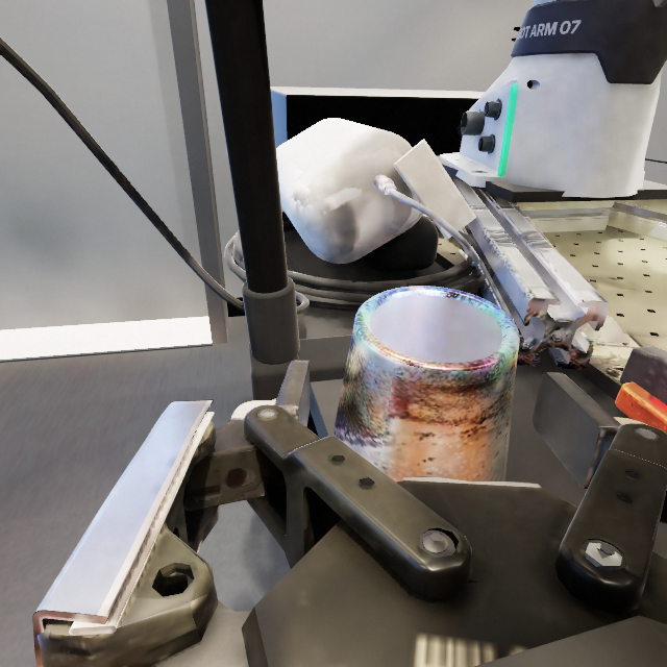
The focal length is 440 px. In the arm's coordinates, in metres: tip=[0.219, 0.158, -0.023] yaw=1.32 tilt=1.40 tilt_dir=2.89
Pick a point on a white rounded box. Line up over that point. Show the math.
White rounded box: pixel (361, 217)
Going straight down, the gripper lands at: (407, 448)
Error right in the image: about -0.020 m
Error up in the image: about 0.148 m
Image right, in the arm's axes = (cos(yaw), sin(yaw)) = (cos(1.32), sin(1.32)) = (0.248, 0.969)
Image up, in the arm's axes = (-sin(yaw), cos(yaw)) = (-0.969, 0.248)
Move = error right * image right + error up * image up = -0.020 * (0.248, 0.969) + 0.148 * (-0.969, 0.248) = (-0.148, 0.017) m
Target = tip + move = (0.219, 0.158) + (-0.148, 0.017) = (0.071, 0.175) m
Length of the move = sqrt((-0.148)^2 + 0.017^2) = 0.149 m
Lined up before the move (within 0.02 m)? 0.149 >= 0.02, so no
